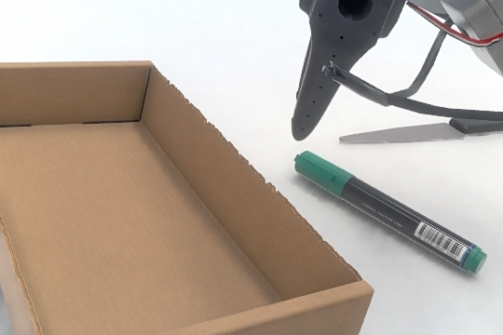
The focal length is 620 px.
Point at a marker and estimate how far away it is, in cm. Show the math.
Location: (469, 254)
Endpoints: (343, 186), (483, 265)
Apparent span = √((483 − 343)² + (265 − 186)²) = 161 px
Real span ≈ 9.7 cm
Depth = focal length × real span ÷ apparent span = 620 × 9.7 ÷ 161 = 37.4 cm
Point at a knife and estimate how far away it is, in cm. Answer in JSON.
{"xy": [441, 129], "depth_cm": 54.7}
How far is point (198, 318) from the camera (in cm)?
27.6
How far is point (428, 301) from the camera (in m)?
0.328
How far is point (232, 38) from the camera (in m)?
0.665
